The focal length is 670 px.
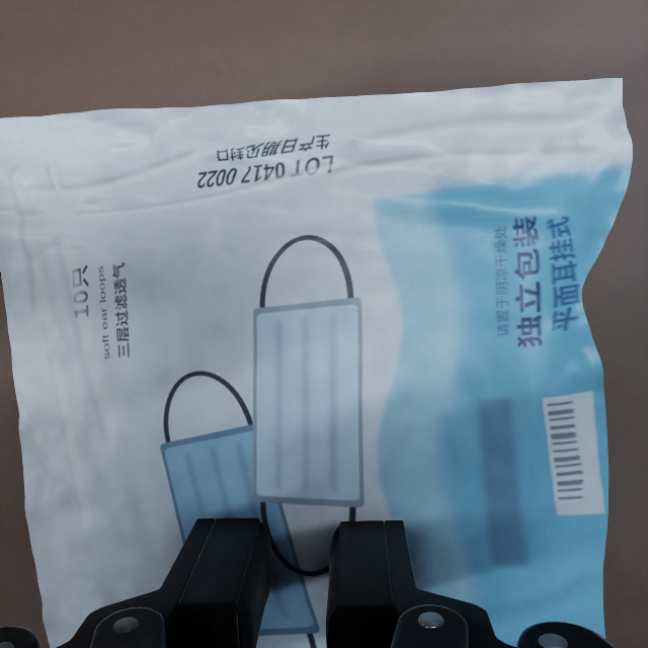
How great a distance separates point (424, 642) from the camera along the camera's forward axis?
10.4cm

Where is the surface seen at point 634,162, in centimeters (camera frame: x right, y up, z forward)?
(10.7, 5.6, 23.3)

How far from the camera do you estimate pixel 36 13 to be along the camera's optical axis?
9.29 inches

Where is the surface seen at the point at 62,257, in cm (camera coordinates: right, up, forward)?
(-6.1, 1.5, 15.7)

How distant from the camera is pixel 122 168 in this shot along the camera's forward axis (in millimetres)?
153

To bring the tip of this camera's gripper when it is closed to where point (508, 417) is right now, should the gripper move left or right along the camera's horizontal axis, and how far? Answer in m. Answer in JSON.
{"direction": "right", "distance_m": 0.047}

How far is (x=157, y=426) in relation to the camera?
160 mm

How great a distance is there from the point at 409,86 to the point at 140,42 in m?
0.095

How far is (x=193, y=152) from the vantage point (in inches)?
5.98

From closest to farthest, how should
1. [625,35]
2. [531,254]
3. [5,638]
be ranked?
1. [5,638]
2. [531,254]
3. [625,35]

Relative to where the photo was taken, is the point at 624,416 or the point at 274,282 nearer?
the point at 274,282

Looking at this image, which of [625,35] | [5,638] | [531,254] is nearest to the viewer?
[5,638]

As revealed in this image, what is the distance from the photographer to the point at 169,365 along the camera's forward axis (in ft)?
0.518

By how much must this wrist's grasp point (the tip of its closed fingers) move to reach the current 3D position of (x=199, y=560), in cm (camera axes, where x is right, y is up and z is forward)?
(-2.1, 0.6, -2.7)

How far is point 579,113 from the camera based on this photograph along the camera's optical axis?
0.482 ft

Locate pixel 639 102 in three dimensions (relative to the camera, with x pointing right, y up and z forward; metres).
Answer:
(0.108, 0.076, 0.231)

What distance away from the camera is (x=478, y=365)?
0.506ft

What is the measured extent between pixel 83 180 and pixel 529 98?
10.1 cm

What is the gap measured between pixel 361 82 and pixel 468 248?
0.109 meters

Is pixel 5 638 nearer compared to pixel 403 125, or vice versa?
pixel 5 638

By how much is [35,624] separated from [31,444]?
0.472 feet

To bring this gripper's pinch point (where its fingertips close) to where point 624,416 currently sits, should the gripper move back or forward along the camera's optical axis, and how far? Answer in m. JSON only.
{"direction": "forward", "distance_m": 0.077}

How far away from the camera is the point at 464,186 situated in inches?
5.86

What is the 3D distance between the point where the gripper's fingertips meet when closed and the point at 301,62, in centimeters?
16.1

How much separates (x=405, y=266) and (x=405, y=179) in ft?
0.063

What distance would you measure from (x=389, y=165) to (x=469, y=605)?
0.091 m
